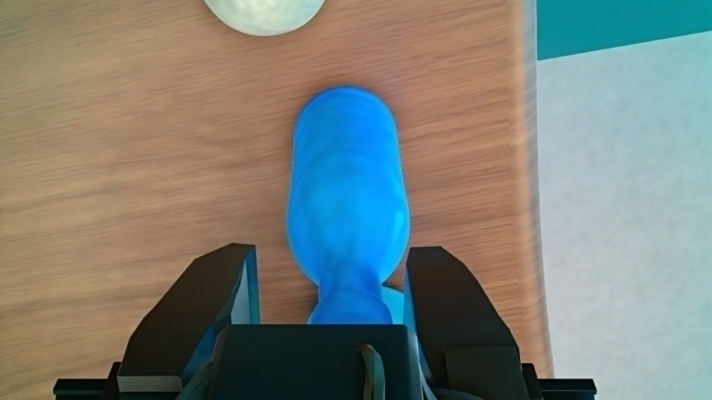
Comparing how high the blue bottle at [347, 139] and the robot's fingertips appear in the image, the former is higher.
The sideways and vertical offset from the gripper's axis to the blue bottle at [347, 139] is 0.4 cm right and 1.4 cm up.
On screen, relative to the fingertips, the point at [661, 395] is lower.
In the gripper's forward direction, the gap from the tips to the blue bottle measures 4.8 cm.
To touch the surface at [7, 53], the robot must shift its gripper 10.1 cm left, 2.5 cm up and 8.7 cm forward.
